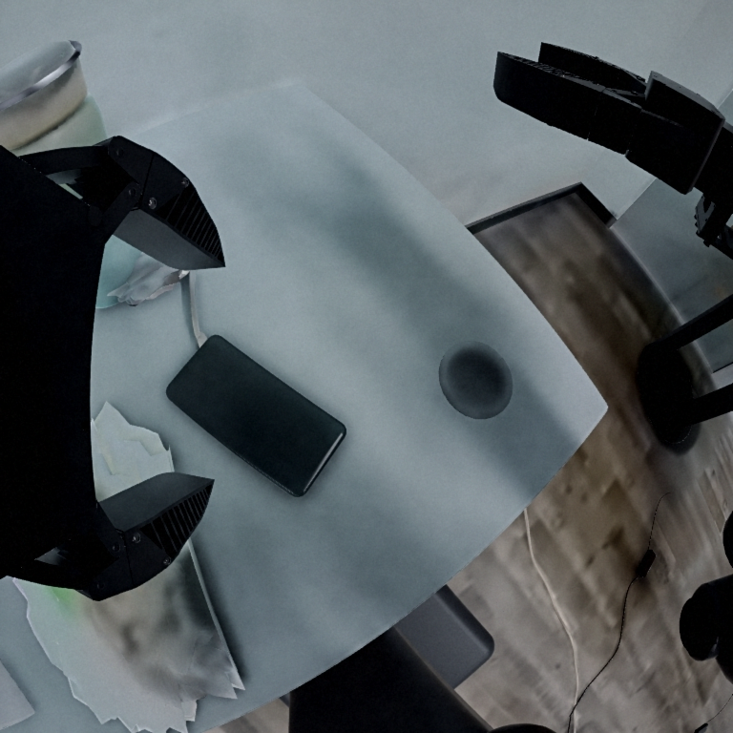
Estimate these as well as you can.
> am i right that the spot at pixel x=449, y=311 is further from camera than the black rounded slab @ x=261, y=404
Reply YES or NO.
YES
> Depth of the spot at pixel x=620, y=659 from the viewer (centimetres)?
85.0 cm
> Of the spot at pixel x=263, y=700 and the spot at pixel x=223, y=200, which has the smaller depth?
The spot at pixel x=263, y=700
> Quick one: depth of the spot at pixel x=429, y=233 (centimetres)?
35.4 cm
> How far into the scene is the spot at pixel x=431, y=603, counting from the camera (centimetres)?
67.3 cm
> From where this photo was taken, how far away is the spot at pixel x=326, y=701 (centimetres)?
27.1 cm
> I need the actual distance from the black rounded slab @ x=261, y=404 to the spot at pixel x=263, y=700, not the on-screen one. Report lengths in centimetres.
22.6 cm
